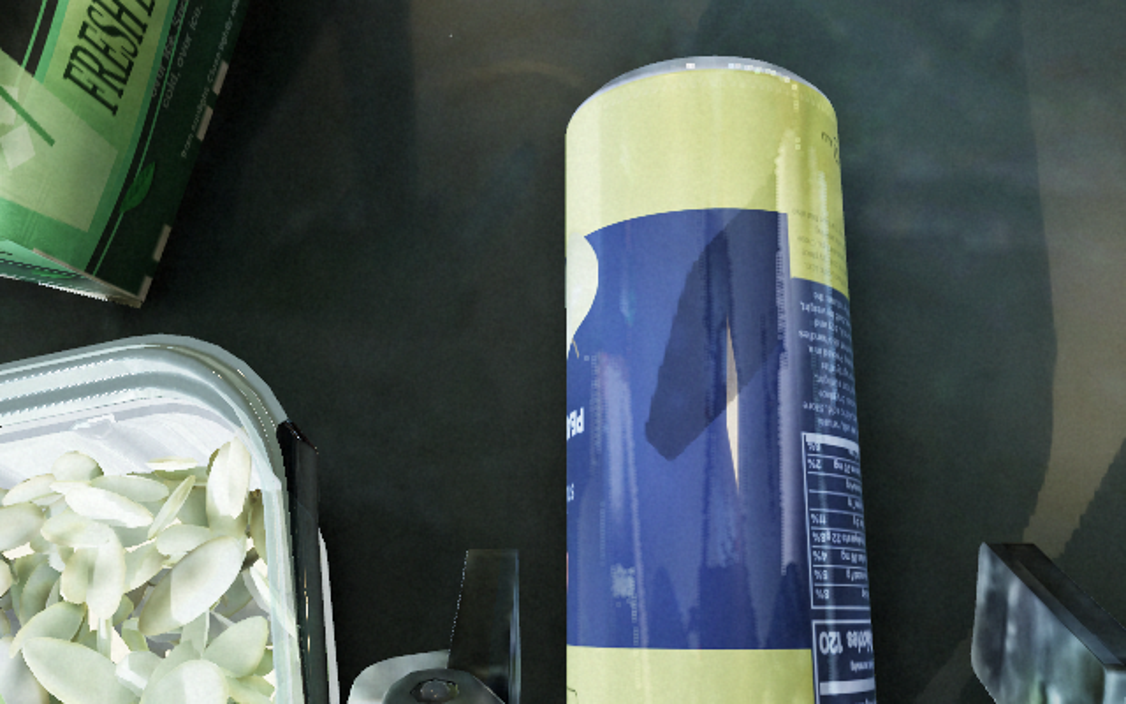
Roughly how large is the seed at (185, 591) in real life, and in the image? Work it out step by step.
Real size ~ 2.8 cm
Opposite edges: (142, 635), (237, 540)
Size in pixels = sqrt((237 - 142)**2 + (635 - 540)**2) = 134 px
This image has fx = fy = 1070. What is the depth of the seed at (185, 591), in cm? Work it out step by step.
Distance = focal length * real size / size in pixels = 1070 * 2.8 / 134 = 22.4 cm
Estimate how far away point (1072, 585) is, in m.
0.14
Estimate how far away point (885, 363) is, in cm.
23.7
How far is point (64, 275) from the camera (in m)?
0.26
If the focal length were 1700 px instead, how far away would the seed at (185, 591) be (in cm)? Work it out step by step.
Distance = focal length * real size / size in pixels = 1700 * 2.8 / 134 = 35.5 cm
